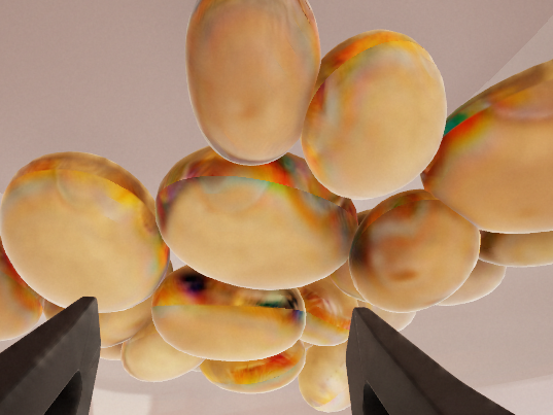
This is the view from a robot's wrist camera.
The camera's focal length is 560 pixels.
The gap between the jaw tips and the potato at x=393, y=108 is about 0.07 m.
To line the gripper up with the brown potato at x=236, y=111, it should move 0.00 m right and 0.03 m up.
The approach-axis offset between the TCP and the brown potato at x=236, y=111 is 0.05 m.
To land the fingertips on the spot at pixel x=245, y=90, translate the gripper 0.00 m right, 0.04 m up and 0.05 m forward.
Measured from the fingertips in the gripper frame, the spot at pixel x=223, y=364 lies 0.00 m left, 0.13 m down and 0.12 m forward.
